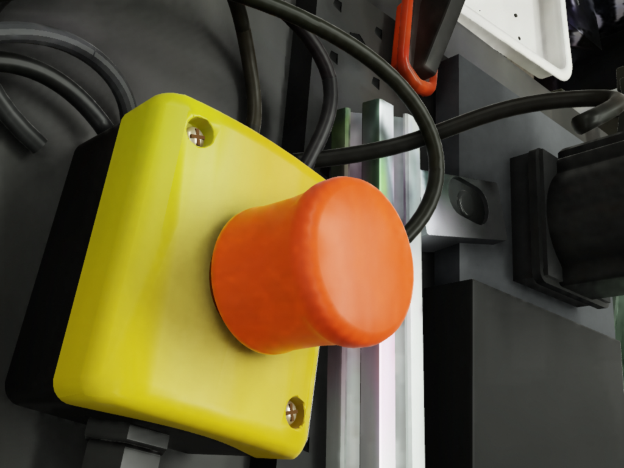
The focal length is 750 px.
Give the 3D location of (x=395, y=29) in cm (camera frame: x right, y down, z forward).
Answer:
(3.7, -9.1, 33.7)

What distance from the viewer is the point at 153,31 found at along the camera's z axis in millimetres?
263

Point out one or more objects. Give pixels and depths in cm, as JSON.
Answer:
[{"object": "yellow emergency stop box", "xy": [308, 269], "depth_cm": 15.7}]

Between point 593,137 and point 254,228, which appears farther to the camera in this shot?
point 593,137

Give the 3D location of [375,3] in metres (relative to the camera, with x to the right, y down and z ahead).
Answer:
(0.030, -0.109, 0.358)

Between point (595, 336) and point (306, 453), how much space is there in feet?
0.580

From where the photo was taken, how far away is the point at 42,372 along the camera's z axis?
18.9 centimetres

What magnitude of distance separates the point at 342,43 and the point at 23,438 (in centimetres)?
15.9

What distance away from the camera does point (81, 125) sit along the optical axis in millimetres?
236

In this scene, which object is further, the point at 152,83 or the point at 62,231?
the point at 152,83

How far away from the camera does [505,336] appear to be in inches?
12.19

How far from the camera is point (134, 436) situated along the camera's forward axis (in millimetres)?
197

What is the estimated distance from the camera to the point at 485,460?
283 millimetres

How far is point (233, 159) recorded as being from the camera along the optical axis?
20.0 cm

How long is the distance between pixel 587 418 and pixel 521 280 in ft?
0.231

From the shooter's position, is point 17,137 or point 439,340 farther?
point 439,340

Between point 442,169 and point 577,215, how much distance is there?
8.9cm

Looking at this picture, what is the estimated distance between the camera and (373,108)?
28.5cm
